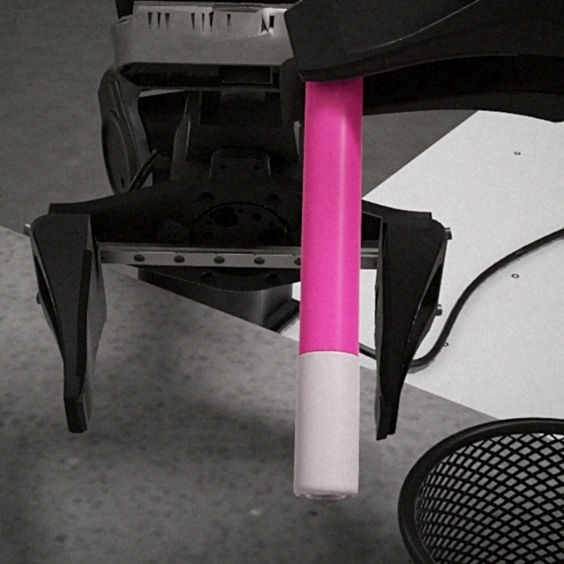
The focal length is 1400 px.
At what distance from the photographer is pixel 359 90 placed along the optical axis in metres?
0.38

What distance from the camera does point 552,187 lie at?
983mm

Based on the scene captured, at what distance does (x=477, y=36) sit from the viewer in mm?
353

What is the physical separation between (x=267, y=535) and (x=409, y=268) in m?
0.12

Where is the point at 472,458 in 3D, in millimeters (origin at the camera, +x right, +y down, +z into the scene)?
(59, 54, 430)

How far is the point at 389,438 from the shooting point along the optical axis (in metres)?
0.58

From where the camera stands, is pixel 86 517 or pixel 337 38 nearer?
pixel 337 38

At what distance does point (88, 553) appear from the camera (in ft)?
1.71

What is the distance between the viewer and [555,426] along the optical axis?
0.43 metres

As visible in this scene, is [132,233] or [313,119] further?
[132,233]

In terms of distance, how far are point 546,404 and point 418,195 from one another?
0.24 metres

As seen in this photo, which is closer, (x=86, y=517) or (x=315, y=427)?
(x=315, y=427)

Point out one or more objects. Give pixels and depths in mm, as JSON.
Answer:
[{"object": "pink pen", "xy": [328, 165], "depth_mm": 368}, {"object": "black mesh bin", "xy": [414, 492], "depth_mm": 403}]

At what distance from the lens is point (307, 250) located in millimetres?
364

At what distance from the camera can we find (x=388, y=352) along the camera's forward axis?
47.6 cm

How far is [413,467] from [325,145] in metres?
0.10

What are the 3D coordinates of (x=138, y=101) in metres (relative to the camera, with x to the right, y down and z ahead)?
(-0.075, -0.094, 0.726)

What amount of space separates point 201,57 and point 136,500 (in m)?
0.18
